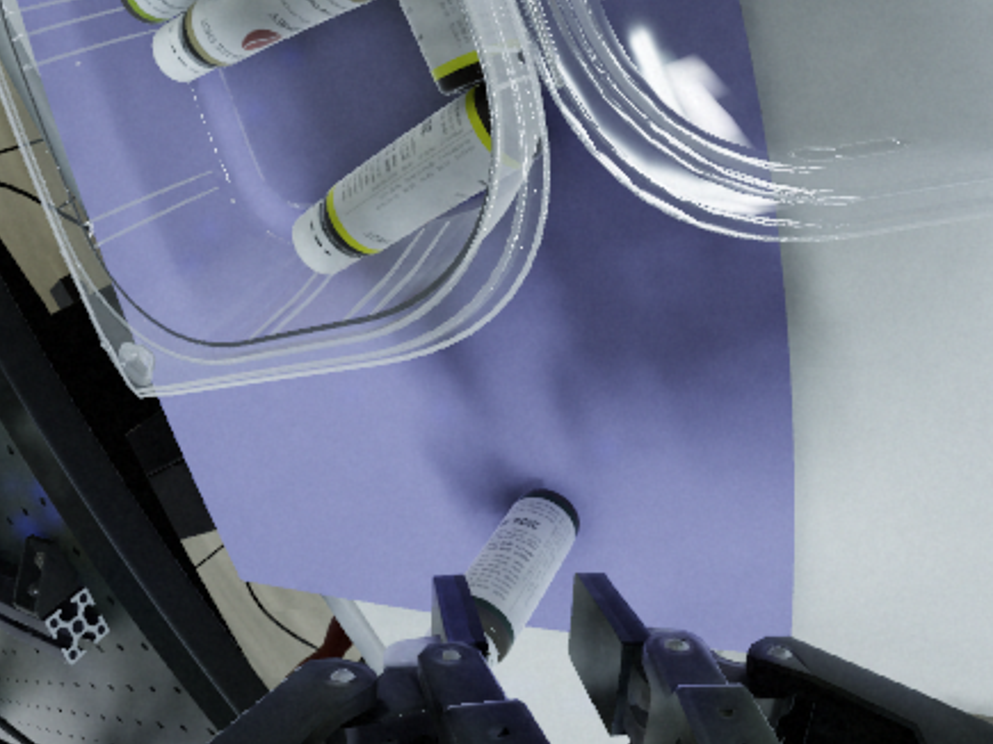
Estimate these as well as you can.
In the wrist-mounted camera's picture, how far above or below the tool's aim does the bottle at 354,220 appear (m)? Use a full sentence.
In the gripper frame, the vertical correction needed to align with the bottle at 354,220 is 0.092 metres up.

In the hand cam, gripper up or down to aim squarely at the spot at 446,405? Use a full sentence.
In the gripper's camera frame, the direction toward the spot at 446,405 is up.

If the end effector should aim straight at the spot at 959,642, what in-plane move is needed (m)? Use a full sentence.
The horizontal and vertical correction to target the spot at 959,642 is 0.153 metres right and 0.028 metres down.

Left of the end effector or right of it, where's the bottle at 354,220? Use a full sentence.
To line up with the bottle at 354,220, the gripper must shift left.

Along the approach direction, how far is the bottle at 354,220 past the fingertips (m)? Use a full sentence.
The bottle at 354,220 lies ahead of the gripper tips, along the gripper axis, by 0.052 metres.

